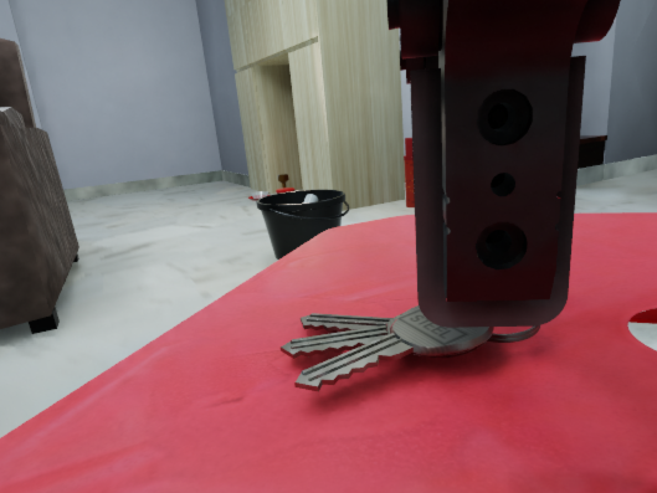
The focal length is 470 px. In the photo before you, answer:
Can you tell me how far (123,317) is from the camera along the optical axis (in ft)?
4.563

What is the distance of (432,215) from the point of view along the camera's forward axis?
0.068 meters

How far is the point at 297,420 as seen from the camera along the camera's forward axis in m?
0.089

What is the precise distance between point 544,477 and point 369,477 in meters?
0.026

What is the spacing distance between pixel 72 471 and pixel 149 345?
0.048 metres

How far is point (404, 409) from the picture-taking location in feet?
0.291

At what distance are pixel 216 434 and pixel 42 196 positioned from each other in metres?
1.703

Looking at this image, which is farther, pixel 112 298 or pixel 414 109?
pixel 112 298

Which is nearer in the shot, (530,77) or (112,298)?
(530,77)

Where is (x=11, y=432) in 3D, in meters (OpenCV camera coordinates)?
(-0.062, 0.037, 0.095)

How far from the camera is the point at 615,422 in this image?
3.09 inches

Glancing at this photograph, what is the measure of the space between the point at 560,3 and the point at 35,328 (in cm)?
154.4

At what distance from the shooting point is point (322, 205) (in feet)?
5.496

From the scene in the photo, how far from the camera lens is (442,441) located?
0.079 meters

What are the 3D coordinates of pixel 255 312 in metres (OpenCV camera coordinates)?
(-0.022, 0.020, 0.144)

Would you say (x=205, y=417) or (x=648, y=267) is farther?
(x=648, y=267)

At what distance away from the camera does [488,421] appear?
0.270 ft
